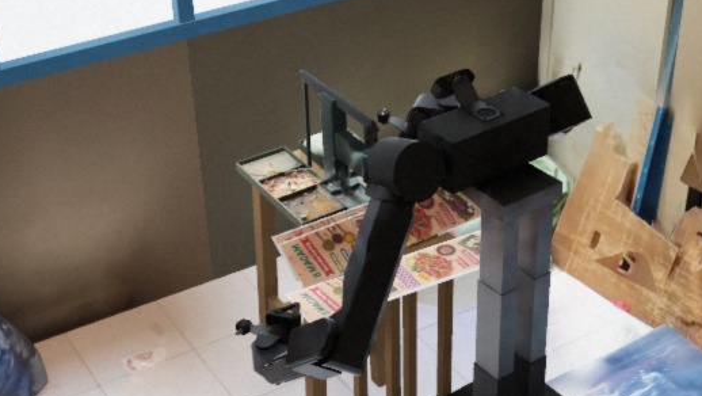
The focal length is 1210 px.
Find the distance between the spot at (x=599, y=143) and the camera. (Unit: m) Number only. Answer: 3.87
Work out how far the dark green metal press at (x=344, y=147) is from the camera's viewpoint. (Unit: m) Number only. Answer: 3.01
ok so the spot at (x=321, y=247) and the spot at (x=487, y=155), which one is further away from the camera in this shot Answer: spot at (x=321, y=247)
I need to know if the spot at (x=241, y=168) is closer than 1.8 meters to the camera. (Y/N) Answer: N.
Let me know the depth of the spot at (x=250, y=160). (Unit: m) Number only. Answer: 3.28
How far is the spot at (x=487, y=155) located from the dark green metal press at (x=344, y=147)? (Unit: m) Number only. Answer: 0.66
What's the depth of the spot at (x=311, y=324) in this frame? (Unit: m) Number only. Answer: 2.38
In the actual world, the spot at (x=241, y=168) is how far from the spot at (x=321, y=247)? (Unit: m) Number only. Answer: 0.45
